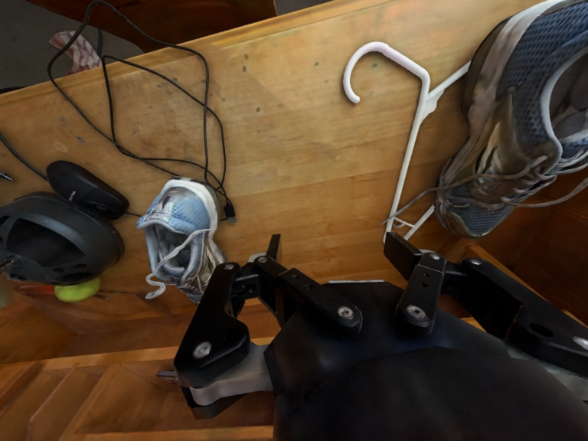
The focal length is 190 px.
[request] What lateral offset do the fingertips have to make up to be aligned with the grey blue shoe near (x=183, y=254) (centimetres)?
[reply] left 24.7
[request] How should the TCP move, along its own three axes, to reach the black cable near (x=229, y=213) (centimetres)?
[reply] left 14.4, down 2.8, forward 14.9
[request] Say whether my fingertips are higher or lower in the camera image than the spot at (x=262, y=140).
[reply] lower
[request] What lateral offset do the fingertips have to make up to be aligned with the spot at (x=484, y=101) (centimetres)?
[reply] right 17.7
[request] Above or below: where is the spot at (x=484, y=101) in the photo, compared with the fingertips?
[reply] above
